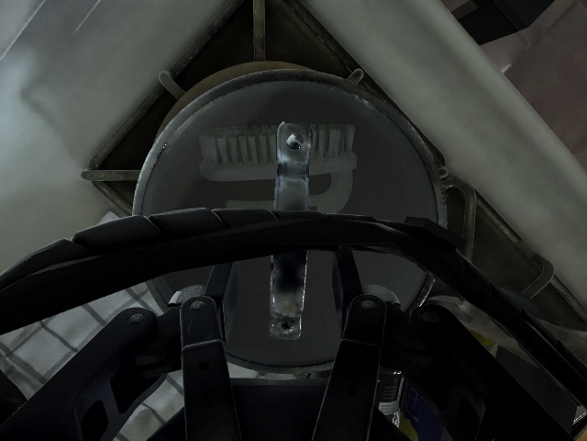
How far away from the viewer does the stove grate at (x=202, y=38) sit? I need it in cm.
Around 32.3 cm.
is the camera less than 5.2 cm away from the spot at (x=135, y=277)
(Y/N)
N.
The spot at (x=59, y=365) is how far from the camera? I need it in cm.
Approximately 38.3 cm.
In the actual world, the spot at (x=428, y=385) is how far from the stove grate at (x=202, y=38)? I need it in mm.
Close to 292 mm.
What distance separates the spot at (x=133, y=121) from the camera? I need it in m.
Maybe 0.339 m.
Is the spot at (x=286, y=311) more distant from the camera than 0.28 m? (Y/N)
N.
